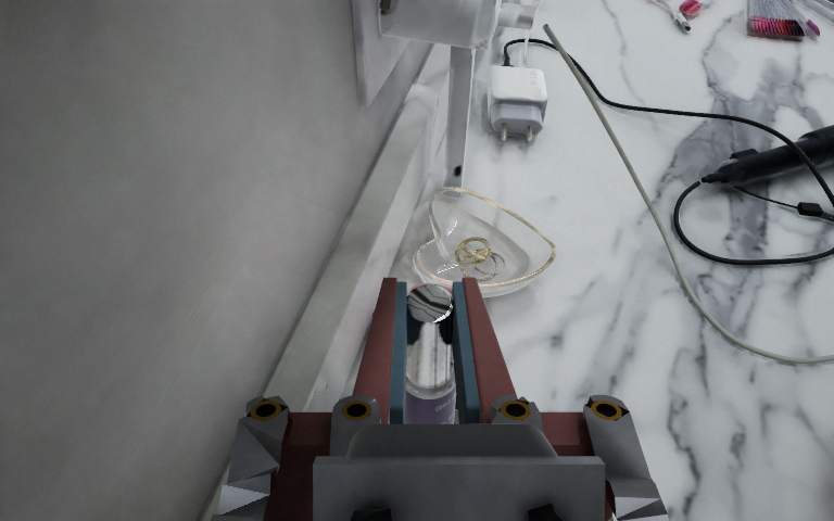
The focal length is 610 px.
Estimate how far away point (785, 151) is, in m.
0.441
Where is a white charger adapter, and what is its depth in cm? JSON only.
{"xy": [526, 102], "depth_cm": 47.7}
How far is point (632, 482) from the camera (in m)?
0.106
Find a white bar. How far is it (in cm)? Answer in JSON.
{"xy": [454, 165], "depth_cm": 41.3}
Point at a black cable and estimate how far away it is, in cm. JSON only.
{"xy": [823, 182], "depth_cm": 42.4}
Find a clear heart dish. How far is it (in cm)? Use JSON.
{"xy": [518, 233], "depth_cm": 38.9}
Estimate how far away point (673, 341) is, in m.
0.354
